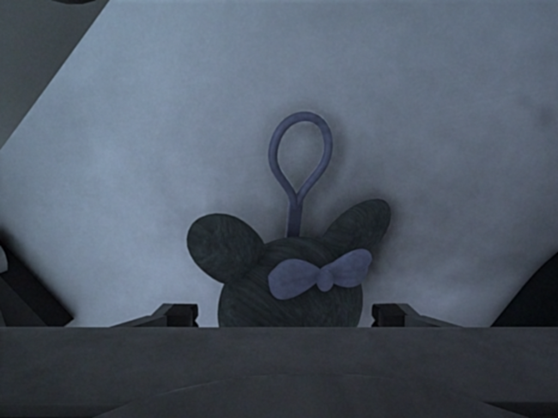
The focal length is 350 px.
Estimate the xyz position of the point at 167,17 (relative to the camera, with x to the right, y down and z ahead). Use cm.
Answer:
(-5.1, -8.7, 15.8)

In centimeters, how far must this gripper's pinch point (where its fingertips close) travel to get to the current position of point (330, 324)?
3.0

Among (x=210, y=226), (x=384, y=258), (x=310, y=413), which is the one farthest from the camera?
(x=384, y=258)

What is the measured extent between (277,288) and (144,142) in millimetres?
107

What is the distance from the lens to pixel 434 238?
16.0 centimetres

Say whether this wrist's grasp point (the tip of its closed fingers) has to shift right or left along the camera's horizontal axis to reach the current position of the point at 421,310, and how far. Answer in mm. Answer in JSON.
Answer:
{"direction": "right", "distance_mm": 67}

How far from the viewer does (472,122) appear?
0.473ft

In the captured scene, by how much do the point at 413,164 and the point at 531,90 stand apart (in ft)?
0.166

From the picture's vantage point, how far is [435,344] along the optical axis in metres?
0.090

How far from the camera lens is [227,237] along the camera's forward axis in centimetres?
12.2

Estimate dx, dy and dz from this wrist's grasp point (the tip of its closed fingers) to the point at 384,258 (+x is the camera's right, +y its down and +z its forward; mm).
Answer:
(48, -25, 12)

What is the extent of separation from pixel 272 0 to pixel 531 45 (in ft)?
0.340

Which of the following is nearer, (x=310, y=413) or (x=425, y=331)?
(x=310, y=413)

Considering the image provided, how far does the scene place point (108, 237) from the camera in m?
0.196

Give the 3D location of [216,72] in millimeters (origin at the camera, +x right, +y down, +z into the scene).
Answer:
(-29, -63, 160)

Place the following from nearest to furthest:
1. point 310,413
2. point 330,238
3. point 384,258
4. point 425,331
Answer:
point 310,413
point 425,331
point 330,238
point 384,258

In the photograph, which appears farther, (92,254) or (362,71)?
(92,254)

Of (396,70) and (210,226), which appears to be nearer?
(210,226)

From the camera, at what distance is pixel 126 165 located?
0.597 ft

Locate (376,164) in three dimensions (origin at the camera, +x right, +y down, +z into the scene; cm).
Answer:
(4.4, -2.0, 15.6)

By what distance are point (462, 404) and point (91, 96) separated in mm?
198

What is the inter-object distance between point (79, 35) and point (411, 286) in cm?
96.3

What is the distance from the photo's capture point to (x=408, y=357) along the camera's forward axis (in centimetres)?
8.3

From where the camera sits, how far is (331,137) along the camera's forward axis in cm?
13.4

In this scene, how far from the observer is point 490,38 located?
13.5 cm

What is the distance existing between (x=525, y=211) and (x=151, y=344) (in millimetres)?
154

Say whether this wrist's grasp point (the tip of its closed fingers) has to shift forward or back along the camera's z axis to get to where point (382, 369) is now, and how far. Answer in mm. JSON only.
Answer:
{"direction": "back", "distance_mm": 76}
